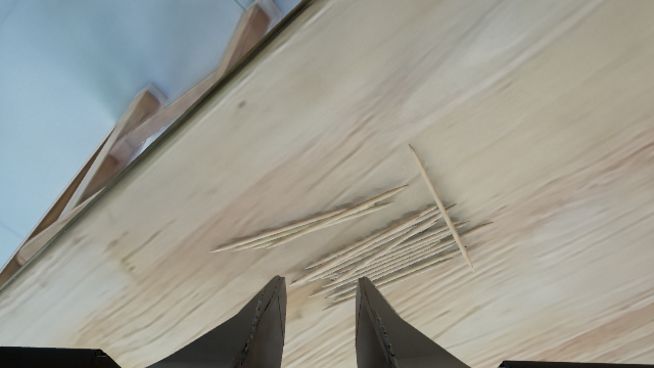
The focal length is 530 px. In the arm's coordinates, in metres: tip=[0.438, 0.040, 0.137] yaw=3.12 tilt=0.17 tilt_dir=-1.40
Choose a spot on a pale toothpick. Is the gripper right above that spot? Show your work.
Pale toothpick: pixel (448, 218)
Where the gripper would land: (331, 153)
Error right in the picture ~ 0.046 m
Error up in the picture ~ -0.024 m
Picture right, in the arm's axes = (cos(yaw), sin(yaw)) = (cos(3.12), sin(3.12)) = (-1.000, 0.022)
Picture up, in the arm's axes = (-sin(yaw), cos(yaw)) = (-0.022, -1.000)
Move = error right * picture right + error up * picture up = 0.046 * (-1.000, 0.022) + (-0.024) * (-0.022, -1.000) = (-0.045, 0.025) m
New position = tip + move = (0.438, 0.040) + (-0.045, 0.025) = (0.393, 0.065) m
Length of the move = sqrt((-0.045)**2 + 0.025**2) = 0.051 m
Lined up (within 0.02 m)? 0.051 >= 0.02, so no
